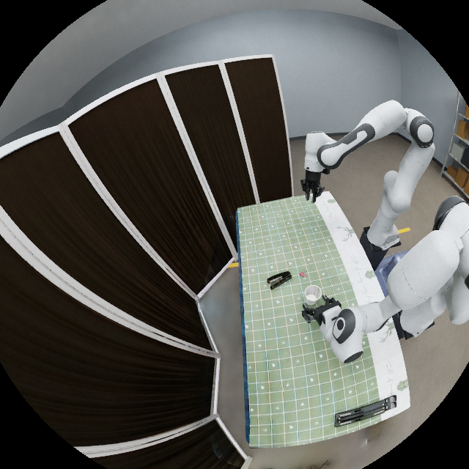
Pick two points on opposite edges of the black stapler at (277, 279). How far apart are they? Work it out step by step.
Actual span ≈ 11.3 cm
Opposite edges: (269, 284), (290, 273)
Span in the image = √((290 - 269)² + (284 - 273)²) = 24 px
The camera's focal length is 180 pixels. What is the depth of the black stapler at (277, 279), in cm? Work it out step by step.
Depth = focal length · actual span / span in the image = 180 · 11.3 / 24 = 84.8 cm
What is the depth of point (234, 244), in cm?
178.0
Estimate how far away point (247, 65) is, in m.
1.014
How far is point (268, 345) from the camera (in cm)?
66.7
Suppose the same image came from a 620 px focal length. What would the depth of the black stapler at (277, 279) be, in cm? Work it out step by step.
Depth = focal length · actual span / span in the image = 620 · 11.3 / 24 = 291.9 cm
